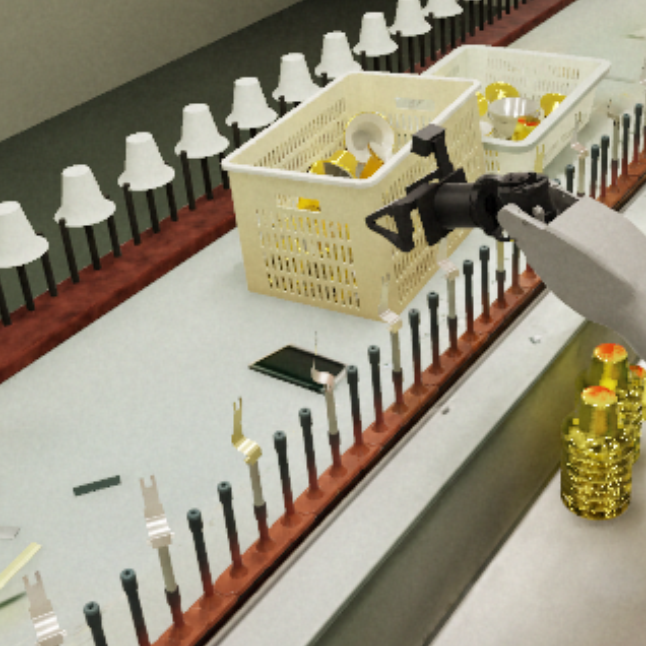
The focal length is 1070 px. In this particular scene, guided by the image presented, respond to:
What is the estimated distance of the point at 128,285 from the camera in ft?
6.216

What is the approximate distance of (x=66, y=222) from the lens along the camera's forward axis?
1845mm

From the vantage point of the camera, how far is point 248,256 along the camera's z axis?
184.8cm

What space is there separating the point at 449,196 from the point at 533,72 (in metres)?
1.226

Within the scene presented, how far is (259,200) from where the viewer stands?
1.766 meters

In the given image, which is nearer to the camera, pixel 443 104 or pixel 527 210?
pixel 527 210

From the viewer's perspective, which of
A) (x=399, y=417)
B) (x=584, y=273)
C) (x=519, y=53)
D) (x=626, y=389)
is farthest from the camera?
(x=519, y=53)

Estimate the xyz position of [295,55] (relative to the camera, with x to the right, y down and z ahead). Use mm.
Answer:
(-59, -566, 2238)

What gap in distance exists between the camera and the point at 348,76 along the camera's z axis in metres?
2.061

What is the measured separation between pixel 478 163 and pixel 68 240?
0.759 metres

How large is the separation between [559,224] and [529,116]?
1099mm

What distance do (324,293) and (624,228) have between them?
0.686 m

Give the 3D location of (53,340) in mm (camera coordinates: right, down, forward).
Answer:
(-442, 27, 1786)

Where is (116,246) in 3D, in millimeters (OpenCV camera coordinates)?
(-375, -140, 1961)

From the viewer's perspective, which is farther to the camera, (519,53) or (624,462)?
(519,53)

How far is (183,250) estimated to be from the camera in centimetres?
198.5

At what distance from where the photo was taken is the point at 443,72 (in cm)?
239.6

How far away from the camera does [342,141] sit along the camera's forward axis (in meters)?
2.092

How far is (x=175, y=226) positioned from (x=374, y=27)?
28.80 inches

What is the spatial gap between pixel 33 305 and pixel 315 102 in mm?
625

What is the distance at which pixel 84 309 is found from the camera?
6.007ft

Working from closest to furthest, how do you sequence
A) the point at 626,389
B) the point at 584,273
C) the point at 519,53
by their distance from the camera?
the point at 584,273, the point at 626,389, the point at 519,53

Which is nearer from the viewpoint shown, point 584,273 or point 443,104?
point 584,273
